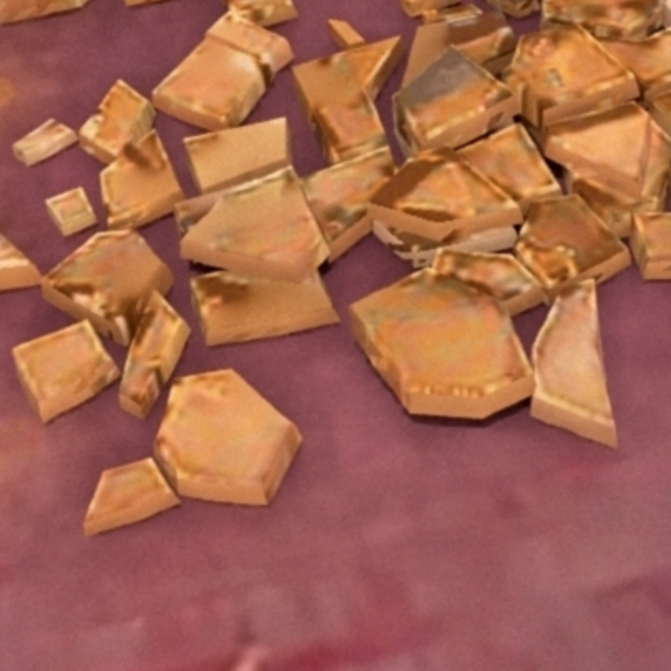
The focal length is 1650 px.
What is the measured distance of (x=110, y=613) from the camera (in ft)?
0.637

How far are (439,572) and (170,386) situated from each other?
0.044 metres

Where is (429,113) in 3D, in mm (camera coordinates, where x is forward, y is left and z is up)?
(224, -13, 30)

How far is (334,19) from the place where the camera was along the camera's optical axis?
0.251 metres

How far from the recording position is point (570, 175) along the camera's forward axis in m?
0.221

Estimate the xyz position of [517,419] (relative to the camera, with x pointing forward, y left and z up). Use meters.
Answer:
(0.204, -0.022, -0.010)

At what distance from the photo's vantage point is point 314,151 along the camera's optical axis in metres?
0.235

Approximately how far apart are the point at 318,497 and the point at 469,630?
0.025 m

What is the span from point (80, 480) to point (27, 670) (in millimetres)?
25

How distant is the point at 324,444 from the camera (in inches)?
8.06

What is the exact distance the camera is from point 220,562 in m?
0.197

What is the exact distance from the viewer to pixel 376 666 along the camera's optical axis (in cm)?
18.6

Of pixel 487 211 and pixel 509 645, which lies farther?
pixel 487 211

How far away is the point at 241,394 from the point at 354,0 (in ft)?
0.254

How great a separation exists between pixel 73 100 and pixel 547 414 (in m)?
0.091

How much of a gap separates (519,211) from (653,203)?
0.059ft

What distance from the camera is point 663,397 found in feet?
0.666

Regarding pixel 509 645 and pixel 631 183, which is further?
pixel 631 183

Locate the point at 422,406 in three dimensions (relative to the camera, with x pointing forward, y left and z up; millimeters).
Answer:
(200, -11, -9)

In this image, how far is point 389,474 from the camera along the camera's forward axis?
20.1cm
